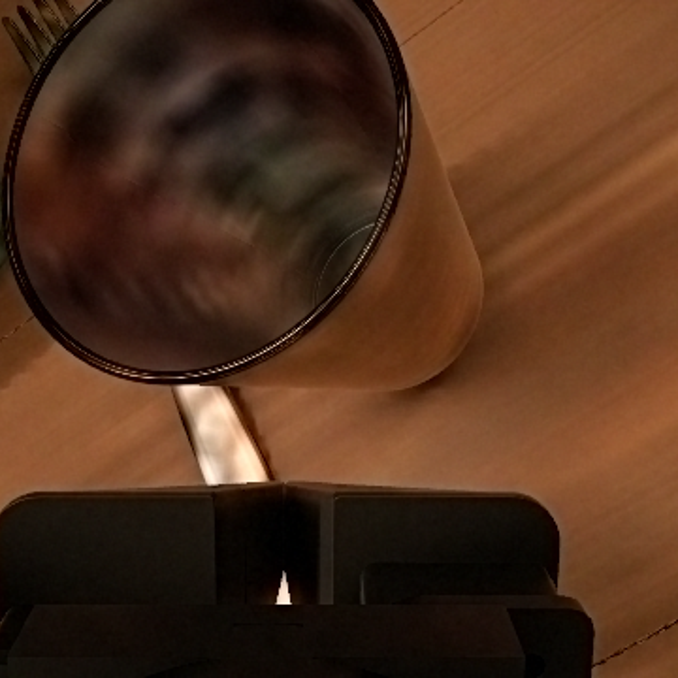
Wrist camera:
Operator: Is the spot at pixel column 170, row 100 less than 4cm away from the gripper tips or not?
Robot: No
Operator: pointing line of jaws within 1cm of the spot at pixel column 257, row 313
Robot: No
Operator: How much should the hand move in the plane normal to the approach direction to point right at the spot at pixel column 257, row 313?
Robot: 0.8cm left and 2.9cm up
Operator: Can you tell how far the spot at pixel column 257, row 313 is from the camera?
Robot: 23.9cm
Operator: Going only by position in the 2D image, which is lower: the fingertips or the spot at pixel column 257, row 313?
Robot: The fingertips
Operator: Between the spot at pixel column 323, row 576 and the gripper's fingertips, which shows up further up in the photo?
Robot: The gripper's fingertips
